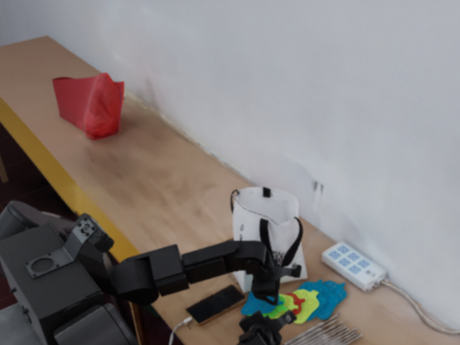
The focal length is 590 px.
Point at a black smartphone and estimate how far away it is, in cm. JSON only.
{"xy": [209, 312], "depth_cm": 169.9}
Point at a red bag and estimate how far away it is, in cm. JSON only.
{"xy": [79, 98], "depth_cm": 262.1}
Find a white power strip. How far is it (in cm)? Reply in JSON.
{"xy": [341, 263], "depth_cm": 182.7}
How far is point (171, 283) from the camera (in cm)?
150.0
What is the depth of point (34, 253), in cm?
111.7
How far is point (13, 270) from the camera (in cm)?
108.0
